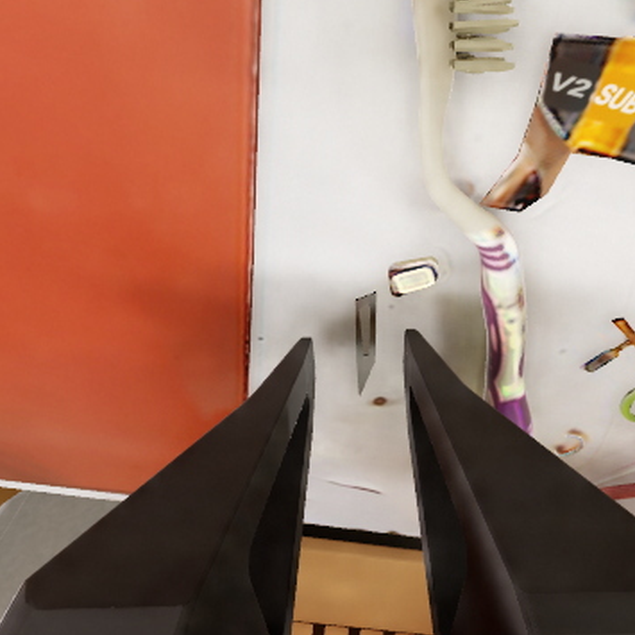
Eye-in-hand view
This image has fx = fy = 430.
**Depth estimate for the small thin scalpel blade @ [364, 365], please.
A. 2.6 inches B. 5.2 inches C. 0.7 inches D. 1.3 inches**
B

**How far from the small thin scalpel blade @ [364, 365] is the spot at pixel [210, 161]?
A. 0.7 inches B. 1.8 inches C. 2.8 inches D. 1.1 inches**
C

**I want the depth gap: how far behind the spot at pixel [210, 161] is the spot at pixel [61, 390]?
A. 3.9 inches B. 1.3 inches C. 2.2 inches**
C

**Depth to the spot at pixel [25, 326], please.
A. 3.4 inches B. 8.4 inches C. 13.3 inches D. 5.4 inches**
D

